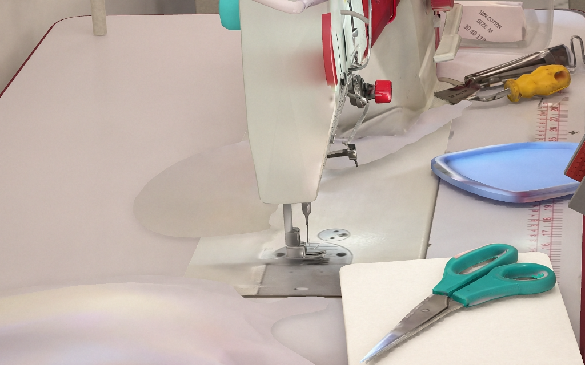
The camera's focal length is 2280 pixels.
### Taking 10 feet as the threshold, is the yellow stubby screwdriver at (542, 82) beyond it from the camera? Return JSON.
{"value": false}

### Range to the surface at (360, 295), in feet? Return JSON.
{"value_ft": 5.3}

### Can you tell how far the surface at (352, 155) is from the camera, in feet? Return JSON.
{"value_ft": 5.4}

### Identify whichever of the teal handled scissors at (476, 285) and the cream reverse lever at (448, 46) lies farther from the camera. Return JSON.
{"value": "cream reverse lever"}

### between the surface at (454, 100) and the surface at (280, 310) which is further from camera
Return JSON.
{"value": "surface at (454, 100)"}

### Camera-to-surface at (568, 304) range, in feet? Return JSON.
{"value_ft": 5.3}

